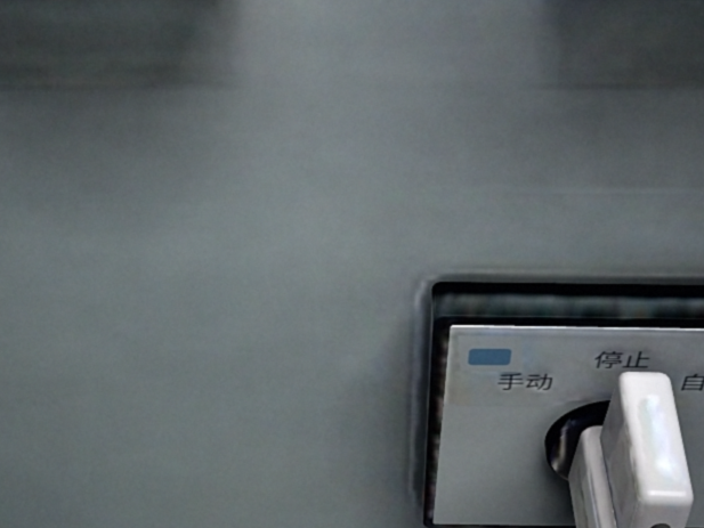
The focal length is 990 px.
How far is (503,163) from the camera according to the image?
0.114 m

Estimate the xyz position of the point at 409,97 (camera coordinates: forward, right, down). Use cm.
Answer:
(10.8, 0.6, -1.8)

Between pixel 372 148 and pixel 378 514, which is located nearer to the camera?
pixel 372 148

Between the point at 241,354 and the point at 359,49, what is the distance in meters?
0.051

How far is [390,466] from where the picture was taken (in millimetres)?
155

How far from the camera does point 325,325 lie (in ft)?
0.436

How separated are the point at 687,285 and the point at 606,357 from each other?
0.014m

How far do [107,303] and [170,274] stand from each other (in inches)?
0.42

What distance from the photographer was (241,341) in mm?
136

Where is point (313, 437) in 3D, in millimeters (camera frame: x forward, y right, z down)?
(150, -6, 26)

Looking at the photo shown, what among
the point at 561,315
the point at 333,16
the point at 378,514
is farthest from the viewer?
the point at 378,514

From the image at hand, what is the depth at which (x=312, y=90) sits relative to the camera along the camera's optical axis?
0.352ft

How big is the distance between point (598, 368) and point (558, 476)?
0.024 meters

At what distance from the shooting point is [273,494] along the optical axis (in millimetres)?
161

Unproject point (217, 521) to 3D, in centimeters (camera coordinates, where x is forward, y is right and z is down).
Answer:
(16.7, -2.3, 4.3)

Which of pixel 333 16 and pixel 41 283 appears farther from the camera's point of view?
pixel 41 283

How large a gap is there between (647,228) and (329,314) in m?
0.042

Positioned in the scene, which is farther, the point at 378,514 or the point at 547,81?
the point at 378,514

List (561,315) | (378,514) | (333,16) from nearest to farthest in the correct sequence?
(333,16)
(561,315)
(378,514)

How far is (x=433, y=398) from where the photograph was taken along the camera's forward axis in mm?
133

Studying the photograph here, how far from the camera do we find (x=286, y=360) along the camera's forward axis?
5.44 inches

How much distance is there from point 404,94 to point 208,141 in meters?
0.023

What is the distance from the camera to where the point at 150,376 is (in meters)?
0.141
